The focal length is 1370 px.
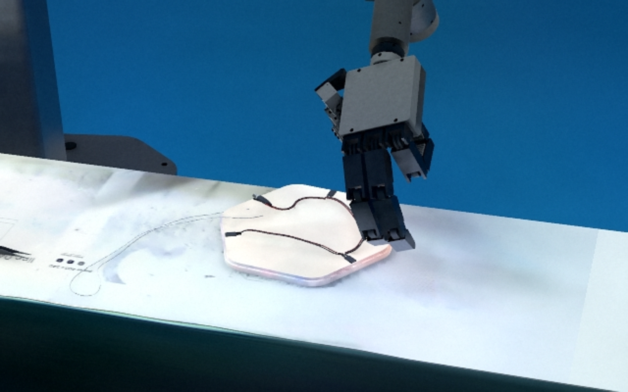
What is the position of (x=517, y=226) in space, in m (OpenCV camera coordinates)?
(0.270, 0.041, 1.816)

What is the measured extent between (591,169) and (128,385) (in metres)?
2.078

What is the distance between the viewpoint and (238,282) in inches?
67.56

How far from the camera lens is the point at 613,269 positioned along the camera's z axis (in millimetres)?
1725

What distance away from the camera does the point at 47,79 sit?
7.855 ft

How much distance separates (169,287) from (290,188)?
0.265 meters

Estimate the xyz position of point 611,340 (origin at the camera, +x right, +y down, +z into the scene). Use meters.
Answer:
(0.348, 0.169, 1.597)

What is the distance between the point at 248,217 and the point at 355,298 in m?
0.223

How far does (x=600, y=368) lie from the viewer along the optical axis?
1551 mm

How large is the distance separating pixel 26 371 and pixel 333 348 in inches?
13.97

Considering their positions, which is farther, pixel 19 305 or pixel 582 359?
pixel 19 305

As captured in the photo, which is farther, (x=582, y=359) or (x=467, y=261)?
(x=467, y=261)

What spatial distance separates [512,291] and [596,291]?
4.02 inches

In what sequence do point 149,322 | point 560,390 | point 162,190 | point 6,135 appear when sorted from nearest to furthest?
point 560,390 < point 149,322 < point 162,190 < point 6,135

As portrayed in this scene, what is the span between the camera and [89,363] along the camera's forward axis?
1.583 m

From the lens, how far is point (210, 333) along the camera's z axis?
1.628 m

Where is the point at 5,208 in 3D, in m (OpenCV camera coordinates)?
(-0.425, 0.017, 1.885)

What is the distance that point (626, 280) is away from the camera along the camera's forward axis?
1.702 meters

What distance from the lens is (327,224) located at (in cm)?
180.5

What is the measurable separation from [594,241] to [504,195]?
1.518m

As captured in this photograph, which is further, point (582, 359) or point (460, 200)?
point (460, 200)

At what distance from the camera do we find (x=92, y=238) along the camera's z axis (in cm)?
181.2

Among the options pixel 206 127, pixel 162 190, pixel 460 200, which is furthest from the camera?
pixel 206 127
